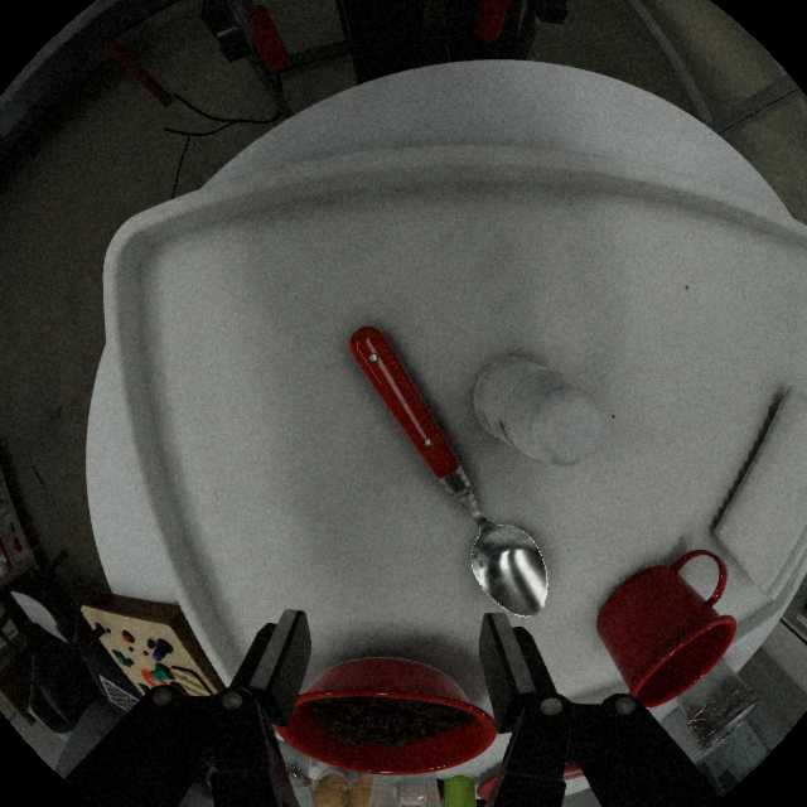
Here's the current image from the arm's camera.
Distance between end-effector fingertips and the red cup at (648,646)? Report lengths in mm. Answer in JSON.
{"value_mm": 175}
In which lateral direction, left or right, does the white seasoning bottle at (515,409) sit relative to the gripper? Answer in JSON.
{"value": "right"}
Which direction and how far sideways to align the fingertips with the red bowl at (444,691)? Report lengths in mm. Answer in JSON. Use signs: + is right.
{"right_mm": 29}
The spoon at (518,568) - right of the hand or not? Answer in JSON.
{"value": true}
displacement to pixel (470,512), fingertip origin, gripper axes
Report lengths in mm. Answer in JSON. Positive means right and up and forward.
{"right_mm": 41, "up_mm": 5, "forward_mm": 84}
